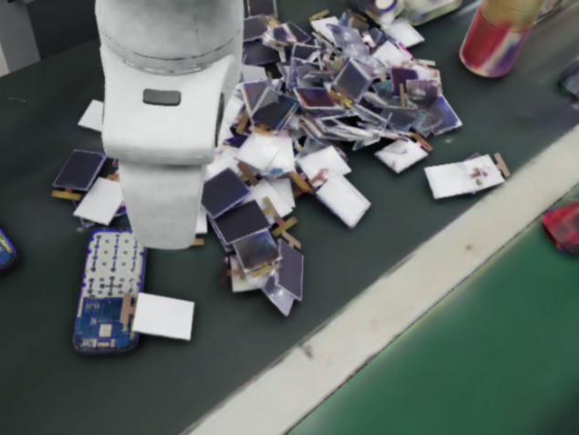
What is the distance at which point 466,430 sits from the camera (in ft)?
1.615

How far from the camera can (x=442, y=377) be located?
51.6cm

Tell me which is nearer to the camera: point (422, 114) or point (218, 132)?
point (218, 132)

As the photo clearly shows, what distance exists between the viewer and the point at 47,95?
640 mm

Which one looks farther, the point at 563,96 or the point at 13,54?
the point at 13,54

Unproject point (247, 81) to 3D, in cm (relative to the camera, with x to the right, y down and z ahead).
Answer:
(-4.3, -13.9, 63.9)

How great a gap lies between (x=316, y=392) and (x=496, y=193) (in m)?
0.288

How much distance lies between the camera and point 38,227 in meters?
0.551

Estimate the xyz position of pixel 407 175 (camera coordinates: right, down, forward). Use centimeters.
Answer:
(12.1, -4.3, 63.5)

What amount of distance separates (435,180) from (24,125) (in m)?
0.407

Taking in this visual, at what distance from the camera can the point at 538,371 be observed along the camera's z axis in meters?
0.529

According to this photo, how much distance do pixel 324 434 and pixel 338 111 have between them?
1.072ft

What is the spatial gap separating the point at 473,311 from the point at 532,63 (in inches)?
14.53

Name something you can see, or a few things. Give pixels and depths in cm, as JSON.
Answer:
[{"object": "loose screen", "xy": [227, 197], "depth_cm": 57.0}]

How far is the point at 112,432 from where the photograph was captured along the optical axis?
1.508 feet

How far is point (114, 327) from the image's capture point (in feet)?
1.628

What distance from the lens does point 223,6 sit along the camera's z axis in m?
0.350
